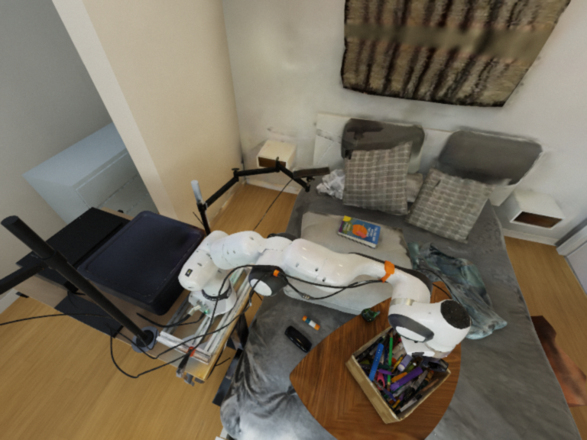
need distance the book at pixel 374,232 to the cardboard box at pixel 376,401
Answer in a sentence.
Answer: Going straight from the book at pixel 374,232 to the cardboard box at pixel 376,401 covers 0.96 metres.
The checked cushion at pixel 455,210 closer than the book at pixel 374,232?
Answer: no
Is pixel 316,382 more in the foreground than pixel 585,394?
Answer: yes
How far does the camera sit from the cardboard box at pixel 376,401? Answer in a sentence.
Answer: The distance from the camera to the cardboard box at pixel 376,401 comes out to 0.75 metres.
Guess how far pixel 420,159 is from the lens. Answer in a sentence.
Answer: Pixel 420,159 has a depth from the camera of 2.17 metres.
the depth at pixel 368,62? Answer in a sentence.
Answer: Seen from the camera, pixel 368,62 lies at a depth of 1.88 metres.
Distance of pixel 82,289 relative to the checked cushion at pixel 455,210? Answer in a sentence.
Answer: The Euclidean distance from the checked cushion at pixel 455,210 to pixel 82,289 measures 2.14 metres.
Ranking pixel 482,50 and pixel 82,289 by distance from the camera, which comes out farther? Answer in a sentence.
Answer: Given pixel 482,50 and pixel 82,289, the farther one from the lens is pixel 482,50.
